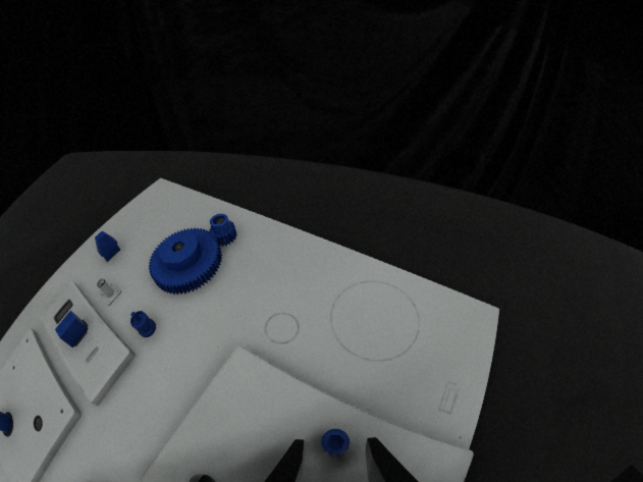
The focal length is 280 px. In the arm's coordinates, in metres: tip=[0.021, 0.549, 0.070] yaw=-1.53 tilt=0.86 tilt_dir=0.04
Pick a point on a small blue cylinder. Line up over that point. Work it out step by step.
Small blue cylinder: at (337, 442)
Going straight down, the gripper lands at: (334, 447)
Error right in the image ≈ 0.001 m
Error up in the image ≈ 0.002 m
Image right, in the arm's axes = (cos(yaw), sin(yaw)) = (cos(-1.53), sin(-1.53)) = (0.041, -0.999)
Image up, in the arm's axes = (-sin(yaw), cos(yaw)) = (0.999, 0.041)
Move = error right × image right + error up × image up = 0.001 × (0.041, -0.999) + 0.002 × (0.999, 0.041) = (0.002, -0.001) m
Goal = tip + move = (0.021, 0.549) + (0.002, -0.001) = (0.023, 0.548) m
Length of the move = √(0.002² + (-0.001)²) = 0.002 m
Lined up before moving (within 0.02 m)? 0.002 < 0.02, so yes
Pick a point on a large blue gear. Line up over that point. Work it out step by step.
Large blue gear: at (198, 270)
Going straight down, the gripper lands at: (334, 447)
Error right in the image ≈ -0.098 m
Error up in the image ≈ 0.115 m
Image right, in the arm's axes = (cos(yaw), sin(yaw)) = (cos(-1.53), sin(-1.53)) = (0.041, -0.999)
Image up, in the arm's axes = (-sin(yaw), cos(yaw)) = (0.999, 0.041)
Move = error right × image right + error up × image up = -0.098 × (0.041, -0.999) + 0.115 × (0.999, 0.041) = (0.111, 0.103) m
Goal = tip + move = (0.021, 0.549) + (0.111, 0.103) = (0.132, 0.652) m
Length of the move = √(0.111² + 0.103²) = 0.151 m
Lined up before moving (within 0.02 m)? 0.151 ≥ 0.02, so no
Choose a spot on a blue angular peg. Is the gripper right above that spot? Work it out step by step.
Blue angular peg: at (108, 248)
Going straight down, the gripper lands at: (334, 447)
Error right in the image ≈ -0.204 m
Error up in the image ≈ 0.135 m
Image right, in the arm's axes = (cos(yaw), sin(yaw)) = (cos(-1.53), sin(-1.53)) = (0.041, -0.999)
Image up, in the arm's axes = (-sin(yaw), cos(yaw)) = (0.999, 0.041)
Move = error right × image right + error up × image up = -0.204 × (0.041, -0.999) + 0.135 × (0.999, 0.041) = (0.127, 0.209) m
Goal = tip + move = (0.021, 0.549) + (0.127, 0.209) = (0.148, 0.758) m
Length of the move = √(0.127² + 0.209²) = 0.245 m
Lined up (within 0.02 m)? 0.245 ≥ 0.02, so no
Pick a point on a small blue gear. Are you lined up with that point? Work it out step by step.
Small blue gear: at (229, 232)
Going straight down, the gripper lands at: (334, 447)
Error right in the image ≈ -0.082 m
Error up in the image ≈ 0.153 m
Image right, in the arm's axes = (cos(yaw), sin(yaw)) = (cos(-1.53), sin(-1.53)) = (0.041, -0.999)
Image up, in the arm's axes = (-sin(yaw), cos(yaw)) = (0.999, 0.041)
Move = error right × image right + error up × image up = -0.082 × (0.041, -0.999) + 0.153 × (0.999, 0.041) = (0.149, 0.088) m
Goal = tip + move = (0.021, 0.549) + (0.149, 0.088) = (0.170, 0.637) m
Length of the move = √(0.149² + 0.088²) = 0.173 m
Lined up (within 0.02 m)? 0.173 ≥ 0.02, so no
